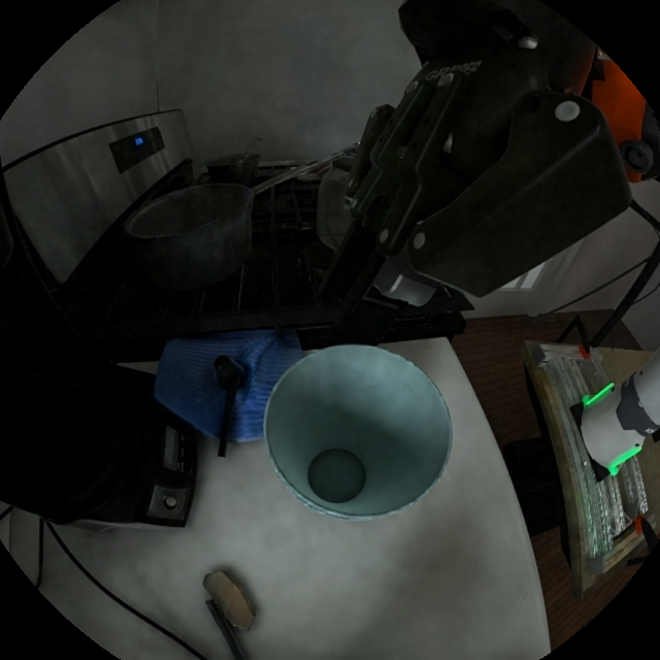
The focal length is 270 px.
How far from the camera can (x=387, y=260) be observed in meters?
0.08

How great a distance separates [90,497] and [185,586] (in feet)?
0.36

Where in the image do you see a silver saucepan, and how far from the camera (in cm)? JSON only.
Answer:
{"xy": [198, 217], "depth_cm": 40.9}

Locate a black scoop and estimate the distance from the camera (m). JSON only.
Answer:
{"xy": [233, 371], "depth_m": 0.263}

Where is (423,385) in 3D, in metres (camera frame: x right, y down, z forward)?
(0.049, 0.029, 0.135)

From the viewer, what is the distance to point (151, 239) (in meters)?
0.26

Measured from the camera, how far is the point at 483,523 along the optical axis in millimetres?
187

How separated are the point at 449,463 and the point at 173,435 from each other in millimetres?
267

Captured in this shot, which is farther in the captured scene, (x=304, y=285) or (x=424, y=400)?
(x=304, y=285)

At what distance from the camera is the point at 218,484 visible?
0.21 metres

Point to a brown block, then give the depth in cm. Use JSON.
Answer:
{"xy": [226, 589], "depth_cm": 13.5}

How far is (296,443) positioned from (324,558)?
0.12 m

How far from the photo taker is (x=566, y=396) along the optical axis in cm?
39.5

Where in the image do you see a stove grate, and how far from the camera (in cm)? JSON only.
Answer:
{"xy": [177, 326], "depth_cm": 28.4}

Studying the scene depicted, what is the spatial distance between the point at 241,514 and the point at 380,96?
44.74 inches

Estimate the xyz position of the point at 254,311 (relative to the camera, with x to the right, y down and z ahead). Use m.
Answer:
(-0.088, -0.021, 0.303)

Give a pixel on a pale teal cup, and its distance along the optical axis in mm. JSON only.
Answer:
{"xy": [351, 399], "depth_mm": 174}

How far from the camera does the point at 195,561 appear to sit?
0.15 meters

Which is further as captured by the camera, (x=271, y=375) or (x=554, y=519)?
(x=554, y=519)

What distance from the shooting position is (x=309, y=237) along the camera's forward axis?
1.446ft

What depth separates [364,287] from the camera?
90 millimetres

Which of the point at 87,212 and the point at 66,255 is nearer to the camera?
the point at 66,255
